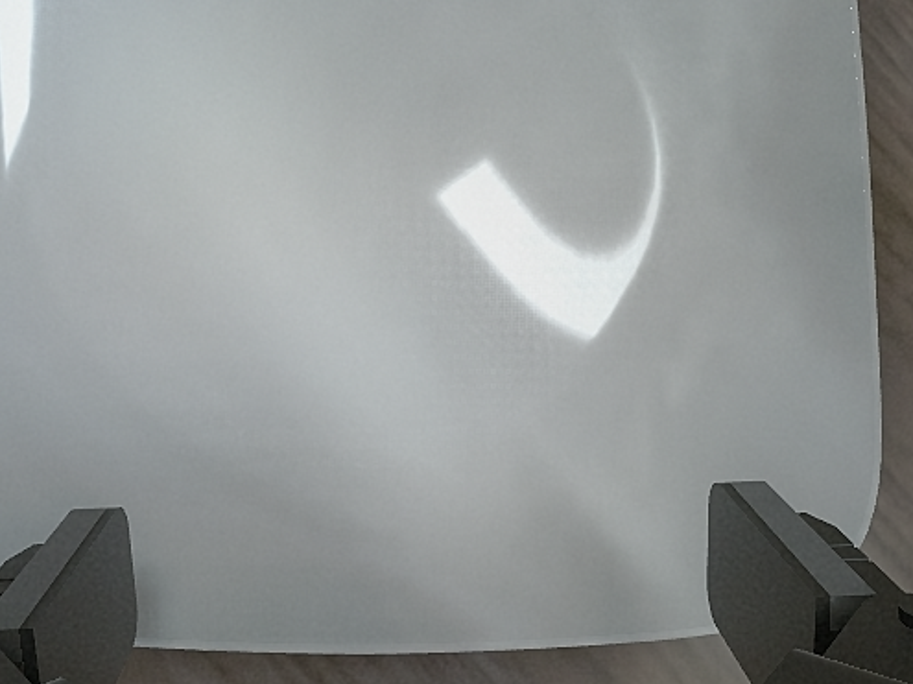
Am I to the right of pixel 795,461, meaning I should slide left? No.
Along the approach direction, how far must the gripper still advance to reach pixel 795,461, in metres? 0.047
